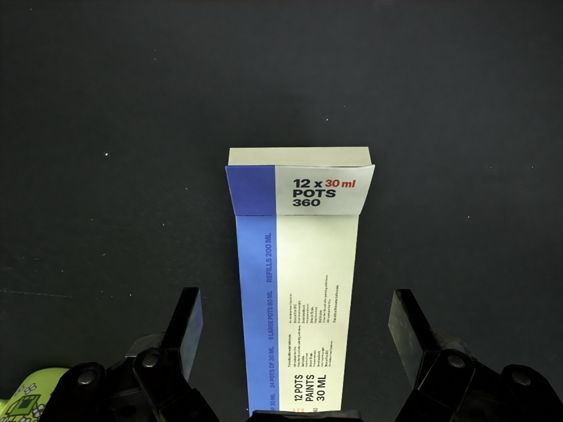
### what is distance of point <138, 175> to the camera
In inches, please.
approx. 9.6 inches

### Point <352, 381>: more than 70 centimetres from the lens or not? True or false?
false

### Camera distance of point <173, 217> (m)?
approx. 0.257 metres

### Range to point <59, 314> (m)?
approx. 0.295 metres

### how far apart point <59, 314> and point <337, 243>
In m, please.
approx. 0.236 metres

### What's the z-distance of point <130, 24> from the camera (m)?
approx. 0.204 metres

